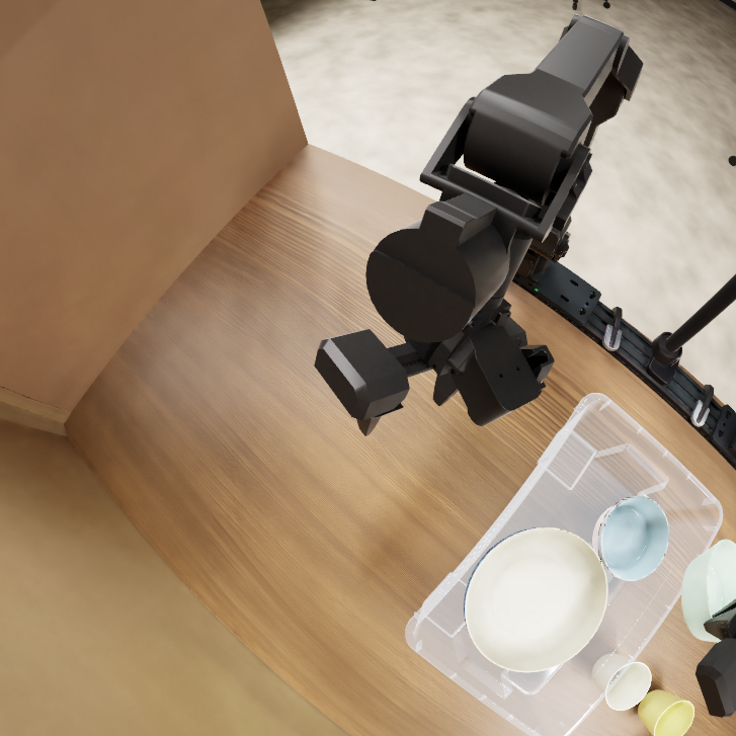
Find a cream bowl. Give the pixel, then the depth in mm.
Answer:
(518, 596), 525 mm

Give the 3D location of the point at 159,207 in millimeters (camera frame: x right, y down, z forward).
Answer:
(-344, -279, 643)

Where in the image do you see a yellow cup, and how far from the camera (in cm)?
(658,710), 40.1 cm

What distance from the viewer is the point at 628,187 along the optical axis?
161.4cm

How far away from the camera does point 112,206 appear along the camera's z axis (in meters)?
0.56

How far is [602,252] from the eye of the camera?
59.94 inches

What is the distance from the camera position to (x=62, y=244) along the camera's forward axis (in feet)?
1.71

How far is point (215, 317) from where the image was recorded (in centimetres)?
74.2

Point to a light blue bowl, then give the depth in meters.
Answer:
(620, 546), 0.534 meters

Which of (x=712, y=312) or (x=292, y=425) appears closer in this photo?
(x=712, y=312)

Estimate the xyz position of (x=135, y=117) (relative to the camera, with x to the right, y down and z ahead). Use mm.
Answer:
(-325, -373, 498)

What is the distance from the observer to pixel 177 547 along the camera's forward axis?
0.62 m

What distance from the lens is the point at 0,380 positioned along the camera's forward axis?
21.02 inches

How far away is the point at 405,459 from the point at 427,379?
0.13m

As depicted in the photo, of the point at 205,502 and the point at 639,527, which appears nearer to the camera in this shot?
the point at 639,527

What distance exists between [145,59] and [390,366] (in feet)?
1.84

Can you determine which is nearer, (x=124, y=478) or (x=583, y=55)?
(x=583, y=55)

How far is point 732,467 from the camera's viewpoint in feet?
1.85

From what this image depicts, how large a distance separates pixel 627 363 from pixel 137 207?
32.87 inches

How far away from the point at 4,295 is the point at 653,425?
1023 mm
